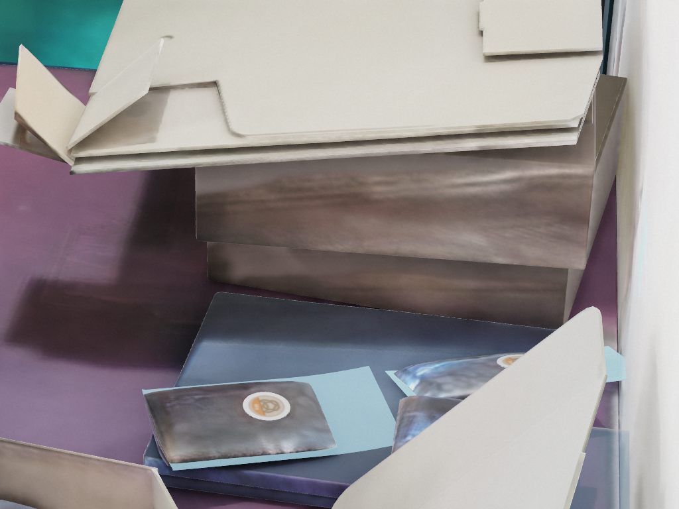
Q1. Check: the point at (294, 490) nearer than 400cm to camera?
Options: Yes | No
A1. Yes

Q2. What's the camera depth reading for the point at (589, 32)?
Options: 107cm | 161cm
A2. 161cm

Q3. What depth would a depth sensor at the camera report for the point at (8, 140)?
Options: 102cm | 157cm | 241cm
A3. 157cm

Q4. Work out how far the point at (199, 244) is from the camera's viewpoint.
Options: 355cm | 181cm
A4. 181cm

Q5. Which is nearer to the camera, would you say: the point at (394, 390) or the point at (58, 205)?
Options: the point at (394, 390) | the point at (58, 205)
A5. the point at (394, 390)

